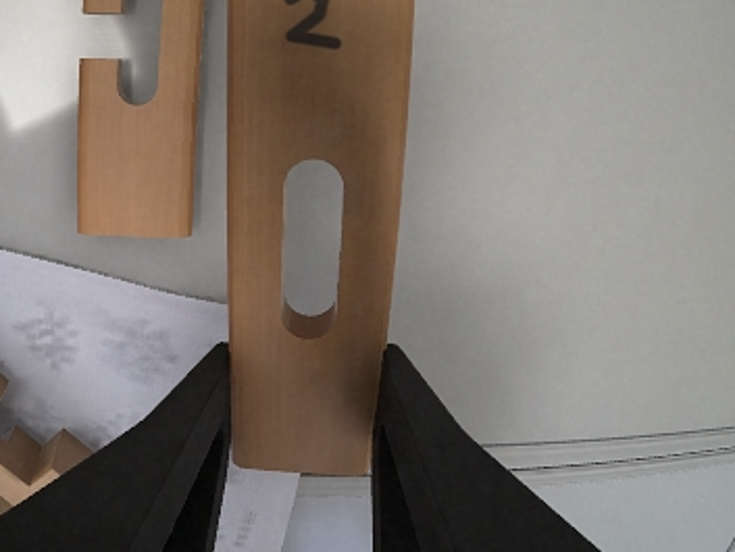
Prompt: Which has the larger depth value, the spot at pixel (165,84) or the spot at pixel (196,382)?
Response: spot at pixel (165,84)

Prompt: What depth would a depth sensor at the camera report for the spot at pixel (123,292) in m? Number only.
Response: 0.145

Prompt: Would the slotted wooden bar seen at (336,109) be farther from the viewpoint than the spot at pixel (175,13)? Yes or no?
Response: No.

Prompt: Okay, the spot at pixel (471,548) versus the spot at pixel (317,119): which one's closer to the camera?
Response: spot at pixel (471,548)

Prompt: Give the depth of the spot at pixel (69,288) relative to the camera. Measure in m. Number only.
Response: 0.140

Prompt: Find the distance between the spot at pixel (471,548) and the slotted wooden bar seen at (336,109). Measure in m. Number only.
Response: 0.062

